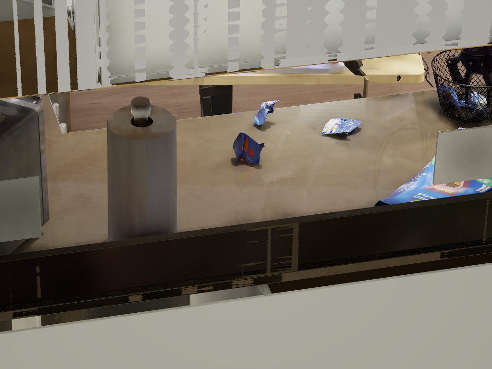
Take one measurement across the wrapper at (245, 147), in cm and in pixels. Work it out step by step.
Real size ≈ 6.2 cm
Edges: (233, 143), (260, 152)
Size in pixels = √((260 − 233)² + (152 − 143)²) = 28 px
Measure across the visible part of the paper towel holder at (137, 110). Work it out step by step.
Real size ≈ 3.4 cm
Edges: (131, 111), (150, 111)
Size in pixels = 150 − 131 = 19 px
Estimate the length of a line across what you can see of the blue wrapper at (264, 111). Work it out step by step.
Real size ≈ 6.0 cm
Edges: (257, 124), (271, 100)
Size in pixels = √((271 − 257)² + (124 − 100)²) = 28 px
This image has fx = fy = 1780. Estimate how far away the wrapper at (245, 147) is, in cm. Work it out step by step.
Depth = focal length × real size / size in pixels = 1780 × 6.2 / 28 = 394.1 cm
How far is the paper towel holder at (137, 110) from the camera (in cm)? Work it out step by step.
Depth = focal length × real size / size in pixels = 1780 × 3.4 / 19 = 318.5 cm
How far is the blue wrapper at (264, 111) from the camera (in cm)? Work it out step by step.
Depth = focal length × real size / size in pixels = 1780 × 6.0 / 28 = 381.4 cm
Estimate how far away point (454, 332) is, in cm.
349.2
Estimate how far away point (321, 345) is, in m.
3.421
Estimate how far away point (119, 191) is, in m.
3.210
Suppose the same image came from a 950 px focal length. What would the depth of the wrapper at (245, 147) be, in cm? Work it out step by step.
Depth = focal length × real size / size in pixels = 950 × 6.2 / 28 = 210.4 cm
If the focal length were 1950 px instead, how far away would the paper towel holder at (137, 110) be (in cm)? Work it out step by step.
Depth = focal length × real size / size in pixels = 1950 × 3.4 / 19 = 348.9 cm
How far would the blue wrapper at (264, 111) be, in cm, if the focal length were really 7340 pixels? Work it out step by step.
Depth = focal length × real size / size in pixels = 7340 × 6.0 / 28 = 1572.9 cm
